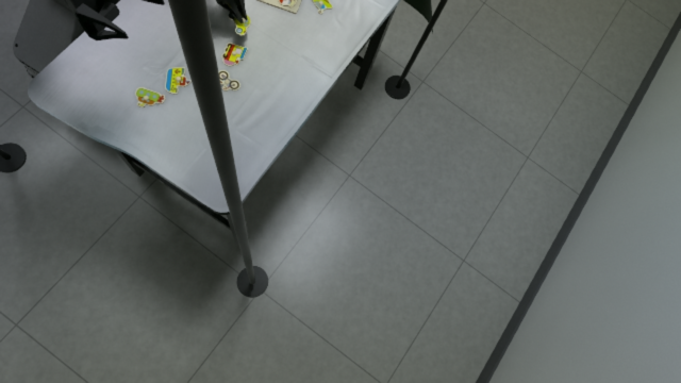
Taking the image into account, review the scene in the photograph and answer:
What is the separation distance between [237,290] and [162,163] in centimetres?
79.2

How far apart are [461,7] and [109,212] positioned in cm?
189.1

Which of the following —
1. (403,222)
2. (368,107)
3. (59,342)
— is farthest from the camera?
(368,107)

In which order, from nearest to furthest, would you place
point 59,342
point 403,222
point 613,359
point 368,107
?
1. point 613,359
2. point 59,342
3. point 403,222
4. point 368,107

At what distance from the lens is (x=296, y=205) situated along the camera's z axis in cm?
191.0

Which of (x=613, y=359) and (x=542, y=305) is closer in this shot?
(x=613, y=359)

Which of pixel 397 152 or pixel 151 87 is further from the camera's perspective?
pixel 397 152

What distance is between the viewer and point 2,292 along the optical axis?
5.419 ft

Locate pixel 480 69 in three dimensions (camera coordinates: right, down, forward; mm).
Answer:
(679, -591, 2250)

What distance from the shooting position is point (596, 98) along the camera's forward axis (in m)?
2.31

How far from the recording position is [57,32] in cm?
150.9

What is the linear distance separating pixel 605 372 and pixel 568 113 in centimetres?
140.2

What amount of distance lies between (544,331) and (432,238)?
1.796 feet

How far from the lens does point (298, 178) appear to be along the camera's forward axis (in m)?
1.95

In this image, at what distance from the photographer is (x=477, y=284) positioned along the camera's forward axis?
193.1 cm

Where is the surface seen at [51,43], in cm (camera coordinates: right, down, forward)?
(-94.6, -48.6, 152.0)

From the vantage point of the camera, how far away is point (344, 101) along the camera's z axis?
2085 millimetres

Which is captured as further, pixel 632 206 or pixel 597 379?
pixel 632 206

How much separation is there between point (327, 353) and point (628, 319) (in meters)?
1.01

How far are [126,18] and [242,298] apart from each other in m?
1.04

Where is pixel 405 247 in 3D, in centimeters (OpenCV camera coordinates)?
(27.2, 23.2, 193.0)

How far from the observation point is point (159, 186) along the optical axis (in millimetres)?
1846

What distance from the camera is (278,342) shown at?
174.5cm
